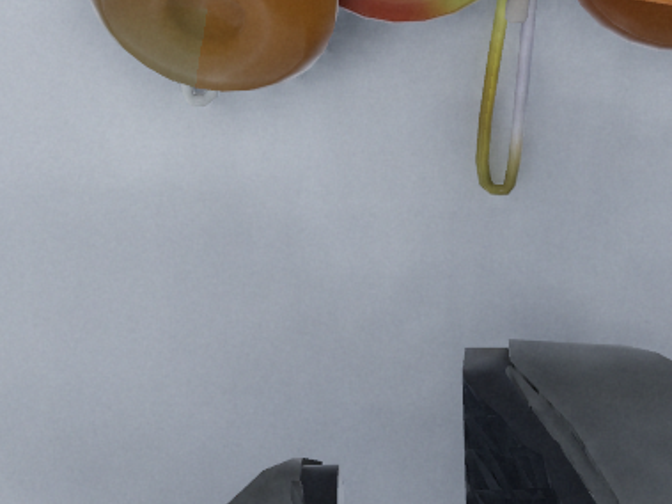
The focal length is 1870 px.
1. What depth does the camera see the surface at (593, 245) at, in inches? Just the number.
7
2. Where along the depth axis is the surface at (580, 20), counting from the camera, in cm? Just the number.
16
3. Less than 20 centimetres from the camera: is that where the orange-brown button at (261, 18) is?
Yes
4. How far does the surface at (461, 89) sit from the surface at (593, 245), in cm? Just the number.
2
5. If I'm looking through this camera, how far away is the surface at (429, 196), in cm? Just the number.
17
